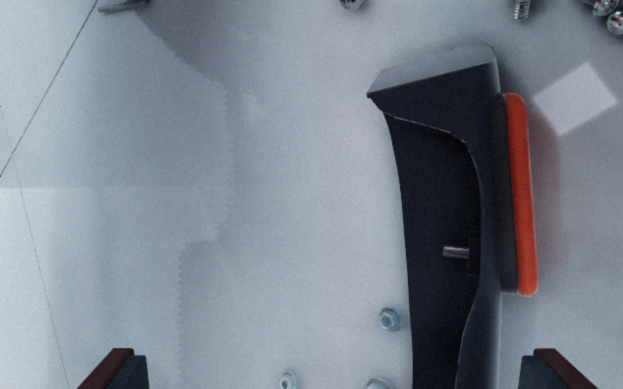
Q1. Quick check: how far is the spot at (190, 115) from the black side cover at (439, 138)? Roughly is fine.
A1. Roughly 21 cm in a straight line.

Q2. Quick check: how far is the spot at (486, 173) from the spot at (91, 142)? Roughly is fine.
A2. Roughly 41 cm in a straight line.

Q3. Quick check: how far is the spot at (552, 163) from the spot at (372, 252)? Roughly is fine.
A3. Roughly 10 cm in a straight line.

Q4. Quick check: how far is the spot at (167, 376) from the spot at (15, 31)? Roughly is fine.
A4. Roughly 49 cm in a straight line.

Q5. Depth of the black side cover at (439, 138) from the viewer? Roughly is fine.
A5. It's 20 cm away.

